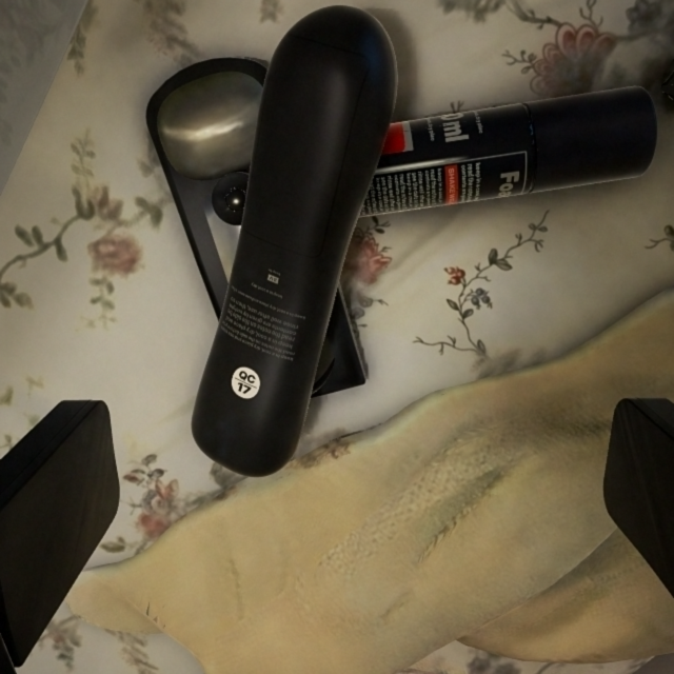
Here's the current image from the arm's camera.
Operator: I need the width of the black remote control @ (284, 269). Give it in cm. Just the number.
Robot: 4.2
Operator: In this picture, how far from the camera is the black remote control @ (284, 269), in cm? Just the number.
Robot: 23.2
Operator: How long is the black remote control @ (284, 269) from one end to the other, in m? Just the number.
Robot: 0.184
